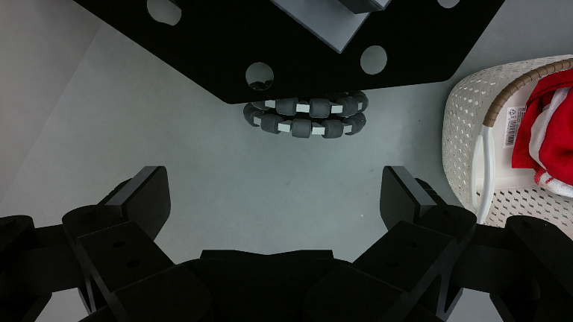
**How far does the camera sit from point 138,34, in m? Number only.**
0.330

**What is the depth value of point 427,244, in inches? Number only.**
3.0

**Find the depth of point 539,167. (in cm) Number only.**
51.5

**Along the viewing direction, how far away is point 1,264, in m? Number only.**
0.083

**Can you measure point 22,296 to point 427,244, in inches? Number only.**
4.0

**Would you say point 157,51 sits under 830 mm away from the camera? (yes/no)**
Yes.

